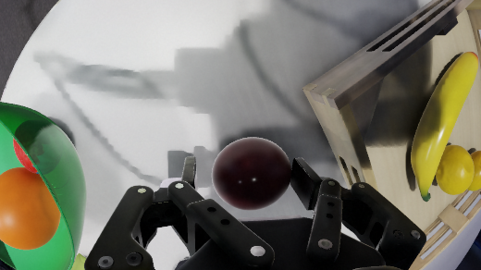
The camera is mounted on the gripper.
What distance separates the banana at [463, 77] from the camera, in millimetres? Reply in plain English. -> The estimated depth of the banana at [463, 77] from the camera is 128 millimetres.
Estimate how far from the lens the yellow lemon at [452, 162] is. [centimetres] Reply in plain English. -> Relative to the camera, the yellow lemon at [452, 162] sits at a depth of 15.4 centimetres.
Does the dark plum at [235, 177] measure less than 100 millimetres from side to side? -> yes
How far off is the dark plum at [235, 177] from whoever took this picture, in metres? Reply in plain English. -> From the lens, the dark plum at [235, 177] is about 0.143 metres away.
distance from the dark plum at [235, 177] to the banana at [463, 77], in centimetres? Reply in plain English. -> The distance separating the dark plum at [235, 177] and the banana at [463, 77] is roughly 24.9 centimetres.
